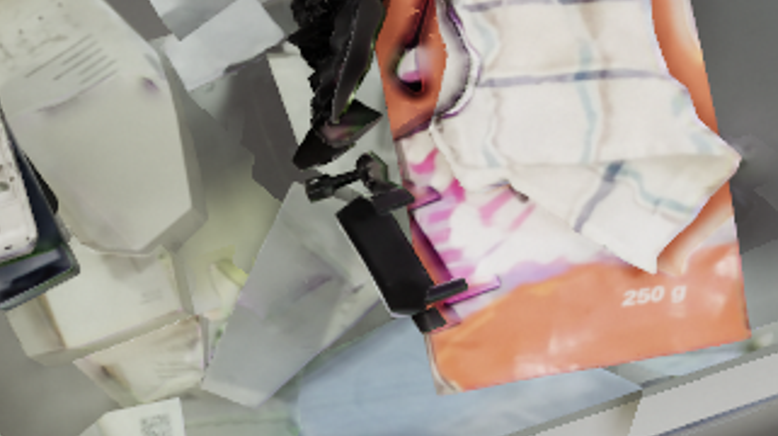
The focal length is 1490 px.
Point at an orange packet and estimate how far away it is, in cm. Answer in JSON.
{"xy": [541, 328], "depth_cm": 99.3}
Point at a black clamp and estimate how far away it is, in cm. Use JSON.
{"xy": [376, 248], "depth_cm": 99.9}
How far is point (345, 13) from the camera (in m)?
1.002
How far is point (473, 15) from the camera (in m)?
1.014
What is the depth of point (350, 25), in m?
1.001
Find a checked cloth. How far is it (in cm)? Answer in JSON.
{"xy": [573, 56], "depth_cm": 100.8}
